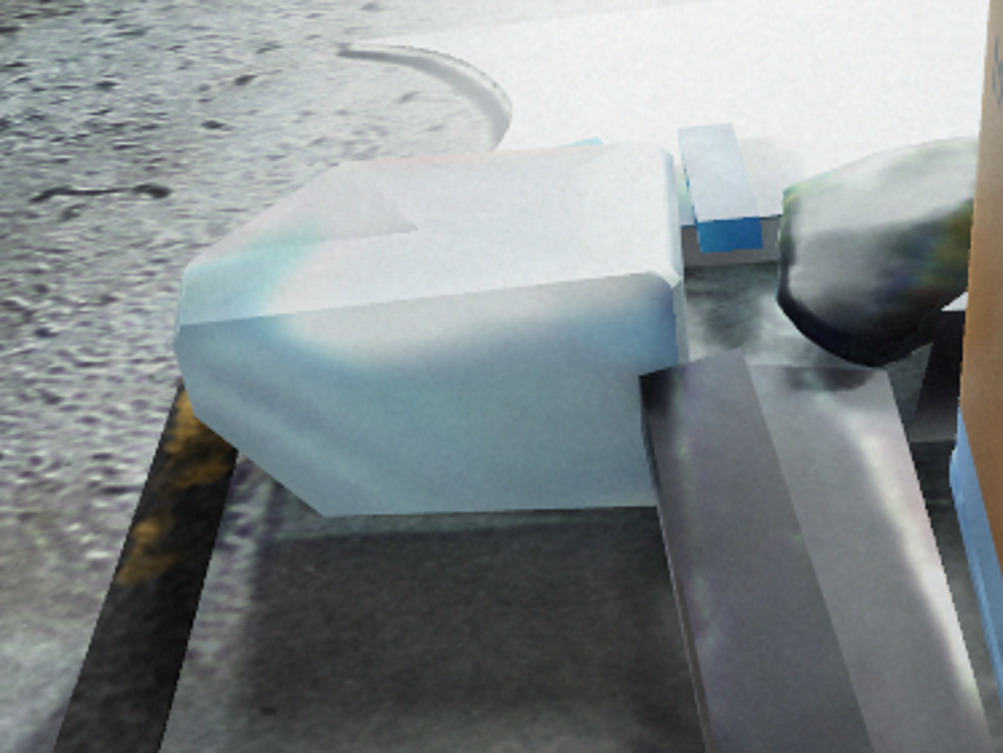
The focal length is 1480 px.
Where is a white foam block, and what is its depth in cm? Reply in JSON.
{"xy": [502, 395], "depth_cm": 34.6}
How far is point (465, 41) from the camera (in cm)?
63.6
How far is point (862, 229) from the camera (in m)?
0.380
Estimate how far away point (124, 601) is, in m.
0.349
